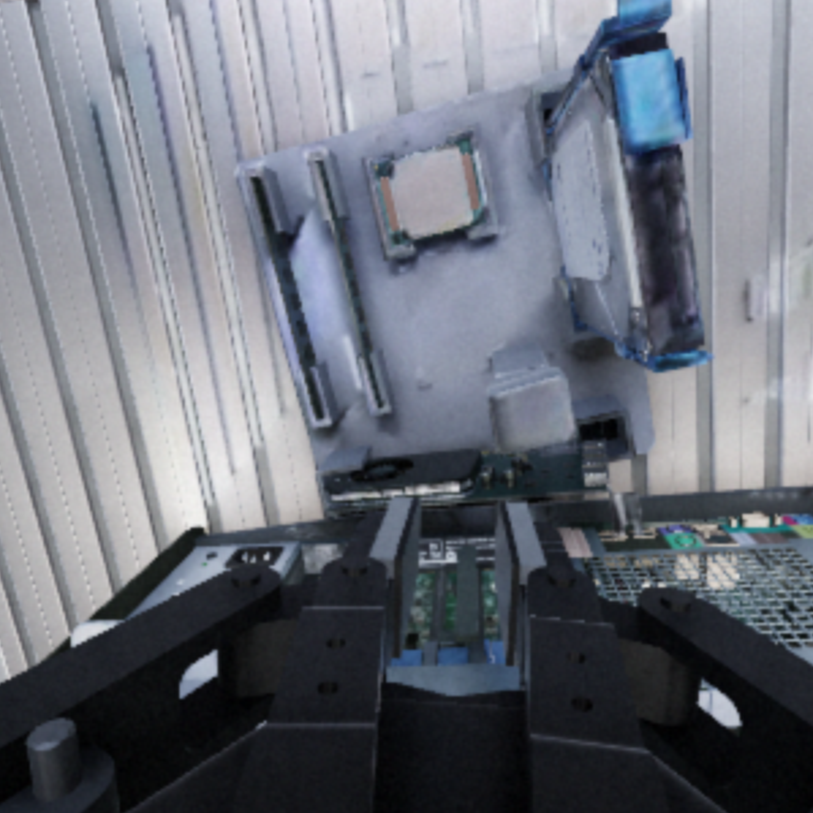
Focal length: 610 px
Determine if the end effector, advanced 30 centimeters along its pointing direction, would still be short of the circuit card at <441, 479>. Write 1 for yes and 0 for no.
0
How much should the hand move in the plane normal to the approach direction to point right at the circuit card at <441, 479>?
left: 0.9 centimeters, down: 3.6 centimeters
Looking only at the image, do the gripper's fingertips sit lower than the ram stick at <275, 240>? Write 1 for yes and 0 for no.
1
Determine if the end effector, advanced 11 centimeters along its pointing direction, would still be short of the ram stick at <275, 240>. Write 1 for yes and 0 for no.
1
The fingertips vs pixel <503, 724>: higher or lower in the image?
higher
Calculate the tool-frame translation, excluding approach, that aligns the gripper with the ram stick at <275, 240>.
left: 10.5 centimeters, up: 8.2 centimeters
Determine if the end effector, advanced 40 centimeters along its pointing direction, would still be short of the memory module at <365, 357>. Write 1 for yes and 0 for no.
0
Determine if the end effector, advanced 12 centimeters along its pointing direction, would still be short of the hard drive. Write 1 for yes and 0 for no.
0
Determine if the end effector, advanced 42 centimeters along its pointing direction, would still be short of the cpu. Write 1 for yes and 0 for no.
0
